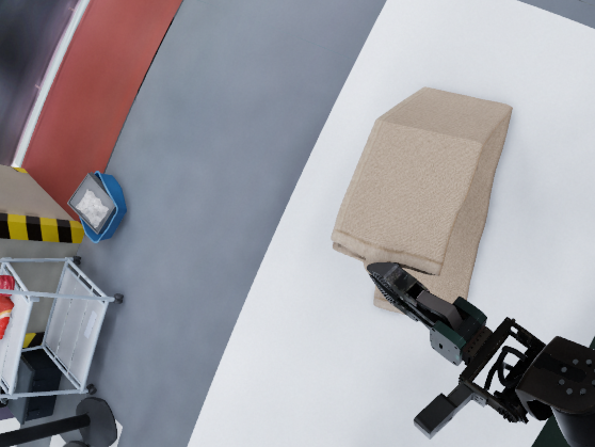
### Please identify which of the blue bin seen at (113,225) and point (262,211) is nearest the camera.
Point (262,211).

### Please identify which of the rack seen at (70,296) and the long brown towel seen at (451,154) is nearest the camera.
The long brown towel.

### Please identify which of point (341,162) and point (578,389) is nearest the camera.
Point (578,389).

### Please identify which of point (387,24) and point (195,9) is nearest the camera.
Point (387,24).

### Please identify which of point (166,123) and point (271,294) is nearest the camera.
Point (271,294).

